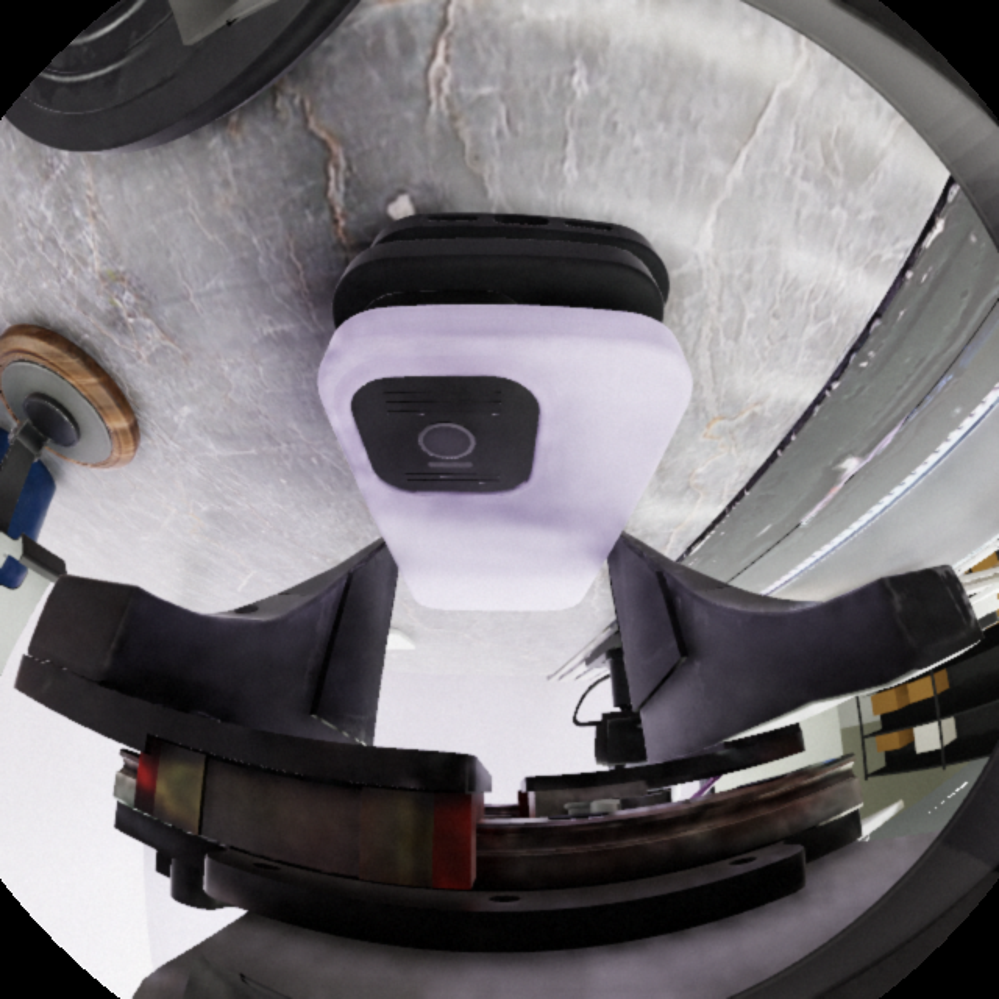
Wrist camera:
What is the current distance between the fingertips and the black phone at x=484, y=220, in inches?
3.7
